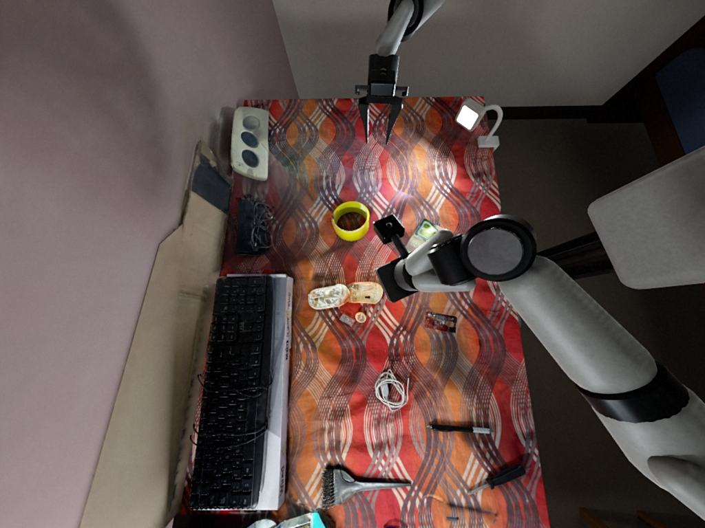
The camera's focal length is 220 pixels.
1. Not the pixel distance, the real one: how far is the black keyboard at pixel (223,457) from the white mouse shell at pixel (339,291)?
My estimate is 16.0 in.
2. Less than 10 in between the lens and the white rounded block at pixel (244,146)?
no
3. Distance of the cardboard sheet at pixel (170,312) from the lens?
The camera is 18.0 in from the cardboard sheet at pixel (170,312).
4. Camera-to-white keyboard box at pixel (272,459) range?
Roughly 17.9 in.
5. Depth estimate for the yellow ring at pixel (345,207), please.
23.2 in, roughly.
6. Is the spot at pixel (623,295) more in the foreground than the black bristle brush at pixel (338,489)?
no
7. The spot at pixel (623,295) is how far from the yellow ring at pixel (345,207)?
Approximately 67.1 in.
